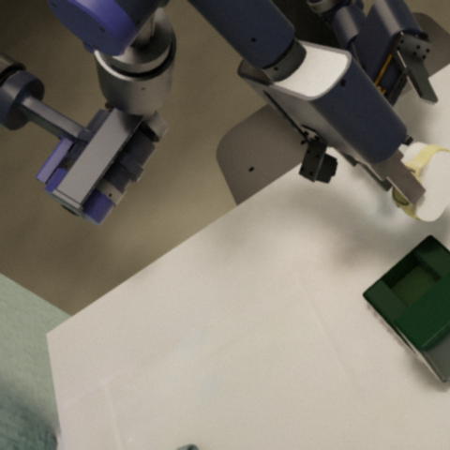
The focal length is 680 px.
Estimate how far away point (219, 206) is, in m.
2.030
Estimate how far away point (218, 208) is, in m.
2.028
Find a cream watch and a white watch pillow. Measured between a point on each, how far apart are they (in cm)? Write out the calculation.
Cream watch: at (430, 151), depth ~ 64.6 cm
White watch pillow: at (443, 183), depth ~ 65.5 cm
Difference across the image ~ 3.3 cm
Depth difference = 65.5 - 64.6 = 0.9 cm
Straight-line distance = sqrt(difference across the image**2 + depth difference**2) = sqrt(3.3**2 + 0.9**2) = 3.4 cm
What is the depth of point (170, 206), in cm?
212.1
